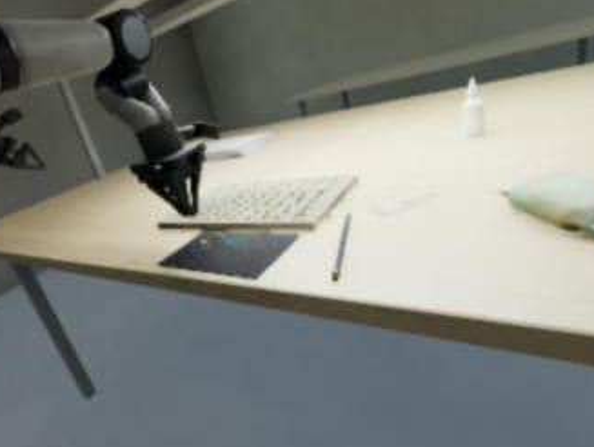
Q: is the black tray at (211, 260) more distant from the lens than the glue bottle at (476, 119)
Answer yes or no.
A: no
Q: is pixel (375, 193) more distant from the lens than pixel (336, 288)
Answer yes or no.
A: yes
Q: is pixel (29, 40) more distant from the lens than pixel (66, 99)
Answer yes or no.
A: no
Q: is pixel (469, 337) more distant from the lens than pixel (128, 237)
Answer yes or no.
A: no
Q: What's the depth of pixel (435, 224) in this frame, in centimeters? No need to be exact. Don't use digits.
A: forty-six centimetres
